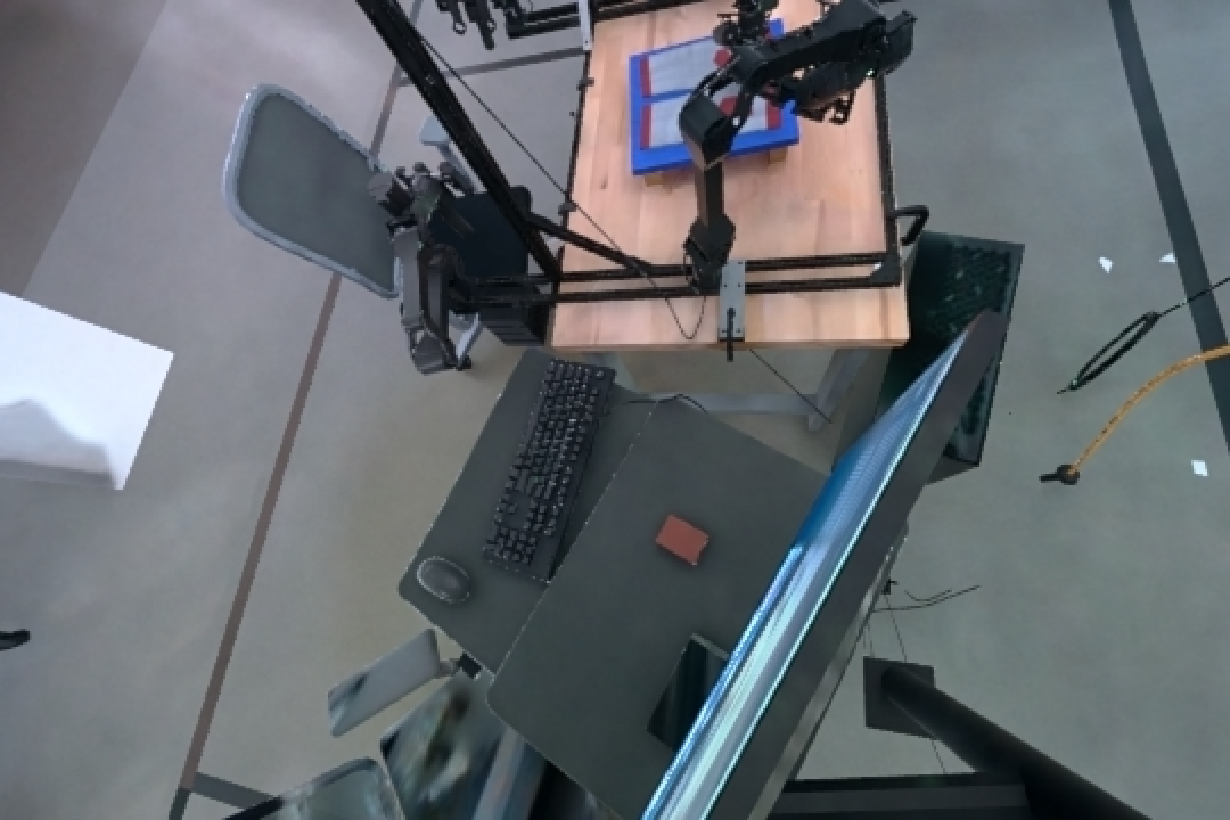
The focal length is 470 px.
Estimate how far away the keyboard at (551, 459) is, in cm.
94.0
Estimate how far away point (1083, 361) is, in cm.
158.7
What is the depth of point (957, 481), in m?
1.57
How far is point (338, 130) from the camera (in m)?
1.50
